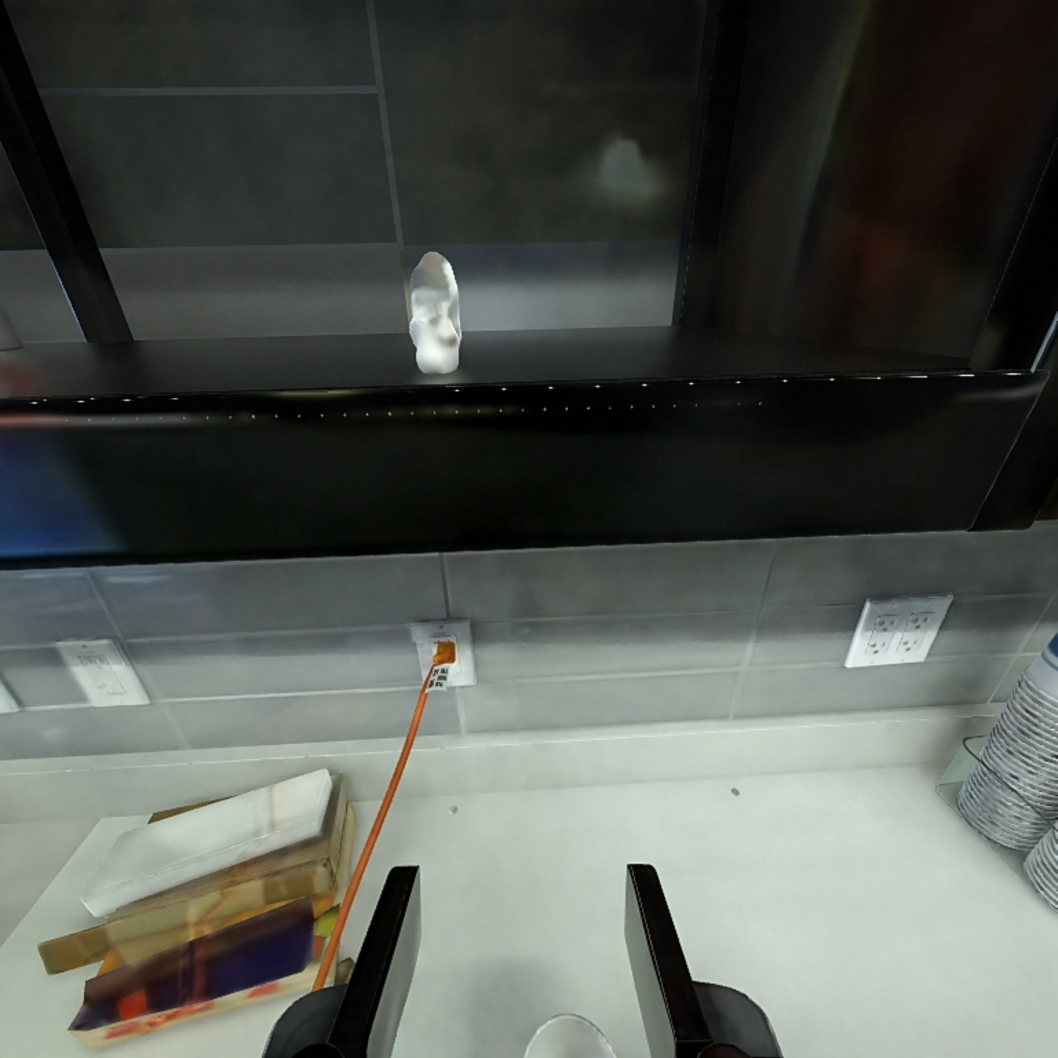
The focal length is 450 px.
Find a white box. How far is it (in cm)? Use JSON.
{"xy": [210, 841], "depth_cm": 53.0}
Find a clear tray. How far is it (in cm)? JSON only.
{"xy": [966, 795], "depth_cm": 63.7}
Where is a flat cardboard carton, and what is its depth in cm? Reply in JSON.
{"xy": [226, 896], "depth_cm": 52.0}
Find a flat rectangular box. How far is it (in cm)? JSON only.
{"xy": [237, 962], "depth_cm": 48.5}
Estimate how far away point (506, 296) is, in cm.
41.3
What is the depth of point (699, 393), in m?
0.127
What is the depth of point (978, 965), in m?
0.507
